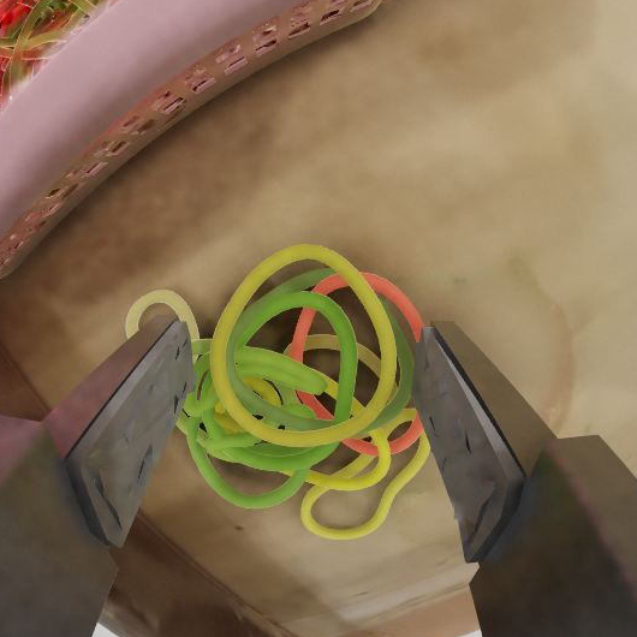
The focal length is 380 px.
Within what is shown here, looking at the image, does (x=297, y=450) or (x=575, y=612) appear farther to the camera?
(x=297, y=450)

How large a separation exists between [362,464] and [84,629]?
70 millimetres

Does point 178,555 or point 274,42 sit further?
point 178,555

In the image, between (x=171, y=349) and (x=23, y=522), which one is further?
(x=171, y=349)

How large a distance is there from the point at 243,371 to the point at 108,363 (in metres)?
0.030

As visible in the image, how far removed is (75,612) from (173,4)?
0.058 m

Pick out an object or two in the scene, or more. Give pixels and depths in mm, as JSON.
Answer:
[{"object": "red rubber band", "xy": [398, 297], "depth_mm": 71}, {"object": "pink plastic basket", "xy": [37, 147], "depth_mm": 24}, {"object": "bright green rubber band", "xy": [340, 412], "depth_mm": 69}, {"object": "dark green rubber band", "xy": [263, 406], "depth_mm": 75}, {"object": "pale yellow rubber band", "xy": [161, 297], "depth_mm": 76}]

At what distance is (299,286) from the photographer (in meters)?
0.073

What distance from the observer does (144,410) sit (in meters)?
0.047

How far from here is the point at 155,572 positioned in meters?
0.090

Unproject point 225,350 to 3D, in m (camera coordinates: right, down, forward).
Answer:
(-0.018, 0.006, 0.071)

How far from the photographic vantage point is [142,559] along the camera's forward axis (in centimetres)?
8.9

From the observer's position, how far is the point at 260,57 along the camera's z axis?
0.058 meters

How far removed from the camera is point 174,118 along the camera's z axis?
63 mm

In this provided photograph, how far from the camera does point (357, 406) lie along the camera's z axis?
0.252ft

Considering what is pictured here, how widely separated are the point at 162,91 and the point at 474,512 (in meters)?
0.071

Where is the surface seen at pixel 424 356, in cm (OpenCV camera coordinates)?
(1.8, 0.6, 6.3)

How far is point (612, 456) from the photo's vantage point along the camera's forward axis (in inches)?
1.03
